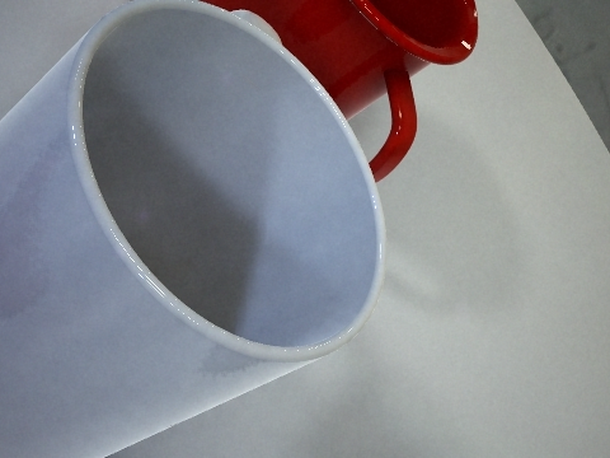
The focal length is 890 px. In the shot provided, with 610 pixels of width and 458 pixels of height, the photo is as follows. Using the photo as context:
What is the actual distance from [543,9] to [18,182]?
1.515 m

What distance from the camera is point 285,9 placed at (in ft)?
0.962

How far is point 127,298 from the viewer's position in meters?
0.155

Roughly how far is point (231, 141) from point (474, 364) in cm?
19.8

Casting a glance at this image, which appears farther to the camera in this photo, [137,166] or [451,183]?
[451,183]

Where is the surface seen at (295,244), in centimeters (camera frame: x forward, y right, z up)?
(22.4, -0.2, -0.4)

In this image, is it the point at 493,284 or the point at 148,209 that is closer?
the point at 148,209

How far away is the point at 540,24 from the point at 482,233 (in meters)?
1.217

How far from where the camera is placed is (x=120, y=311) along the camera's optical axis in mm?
157

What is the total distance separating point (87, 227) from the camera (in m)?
0.152

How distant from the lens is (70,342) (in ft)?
0.551

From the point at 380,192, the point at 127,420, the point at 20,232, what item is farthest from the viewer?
the point at 380,192

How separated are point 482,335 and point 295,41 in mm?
170

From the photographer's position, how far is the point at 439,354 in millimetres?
368

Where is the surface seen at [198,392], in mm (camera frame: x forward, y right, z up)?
(176, -21, -32)

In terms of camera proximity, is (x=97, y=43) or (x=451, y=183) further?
(x=451, y=183)

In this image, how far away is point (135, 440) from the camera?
20.9 centimetres

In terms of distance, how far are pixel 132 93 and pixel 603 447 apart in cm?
31.7

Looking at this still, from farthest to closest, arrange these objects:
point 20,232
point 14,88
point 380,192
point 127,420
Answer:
point 380,192
point 14,88
point 127,420
point 20,232

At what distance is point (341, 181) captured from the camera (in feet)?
0.704

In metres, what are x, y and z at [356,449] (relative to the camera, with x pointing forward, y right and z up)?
(0.311, 0.018, -0.077)

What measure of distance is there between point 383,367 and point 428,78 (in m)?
0.183

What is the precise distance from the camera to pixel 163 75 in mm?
212
